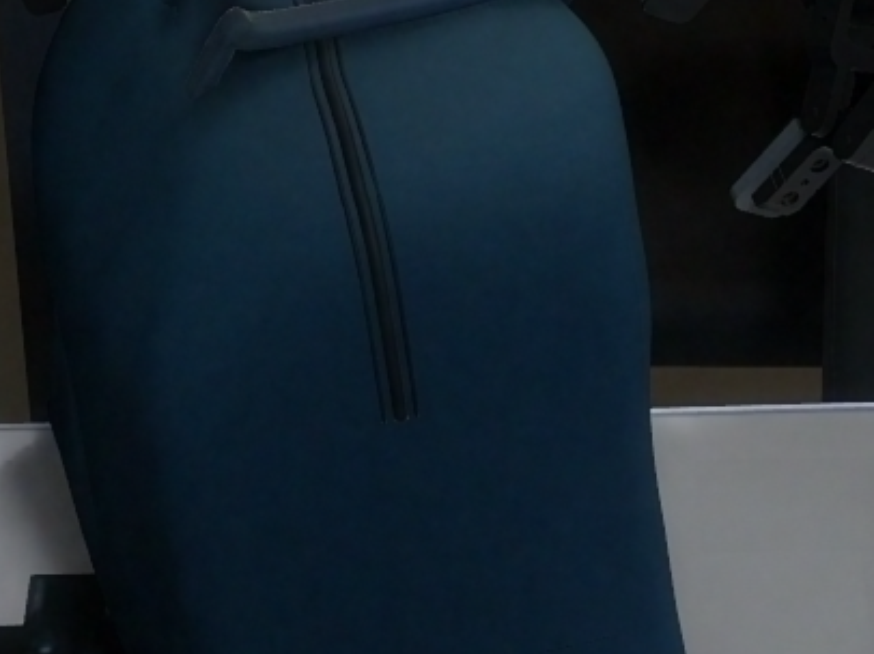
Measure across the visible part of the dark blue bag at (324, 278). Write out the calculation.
Physical size ~ 17.9 cm
Opposite edges: (54, 307), (643, 244)
Apparent size = sqrt((643 - 54)**2 + (307 - 244)**2) = 592 px
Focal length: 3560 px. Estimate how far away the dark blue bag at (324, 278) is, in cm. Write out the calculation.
Distance = focal length * physical size / apparent size = 3560 * 17.9 / 592 = 107.6 cm
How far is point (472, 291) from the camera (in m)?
1.010
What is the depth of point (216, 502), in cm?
100.6
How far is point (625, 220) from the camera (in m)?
1.024
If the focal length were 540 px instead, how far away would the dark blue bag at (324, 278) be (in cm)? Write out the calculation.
Distance = focal length * physical size / apparent size = 540 * 17.9 / 592 = 16.3 cm
